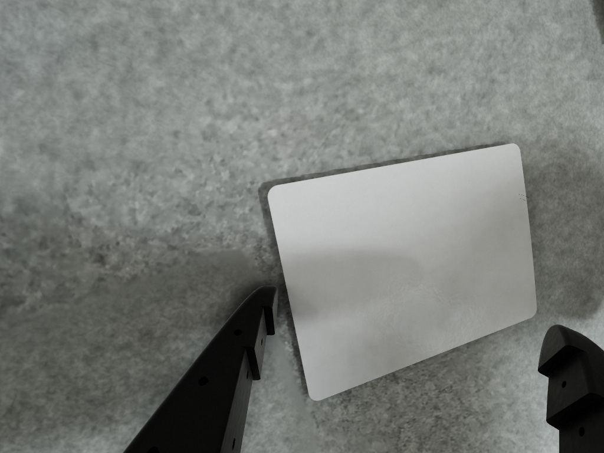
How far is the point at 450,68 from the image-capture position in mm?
79

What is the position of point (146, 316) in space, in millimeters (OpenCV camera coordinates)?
(-39, 22, 62)

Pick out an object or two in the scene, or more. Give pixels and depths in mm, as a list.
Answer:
- white card (429, 267): 77 mm

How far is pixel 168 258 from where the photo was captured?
6.2cm

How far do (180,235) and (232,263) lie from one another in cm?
1.5

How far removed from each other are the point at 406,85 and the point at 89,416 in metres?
0.122

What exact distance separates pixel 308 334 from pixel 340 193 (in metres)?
0.040

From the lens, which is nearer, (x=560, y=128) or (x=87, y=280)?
(x=87, y=280)

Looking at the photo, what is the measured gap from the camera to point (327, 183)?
2.69 inches

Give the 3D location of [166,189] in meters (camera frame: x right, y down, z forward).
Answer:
(-0.034, -0.009, 0.062)

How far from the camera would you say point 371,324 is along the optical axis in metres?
0.073

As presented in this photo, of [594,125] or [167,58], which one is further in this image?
[594,125]

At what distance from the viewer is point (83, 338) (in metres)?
0.059

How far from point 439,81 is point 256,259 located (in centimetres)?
7.9

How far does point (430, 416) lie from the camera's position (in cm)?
8.2

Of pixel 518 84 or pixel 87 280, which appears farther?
pixel 518 84

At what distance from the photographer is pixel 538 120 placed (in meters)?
0.088

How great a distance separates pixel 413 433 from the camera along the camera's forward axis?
81mm
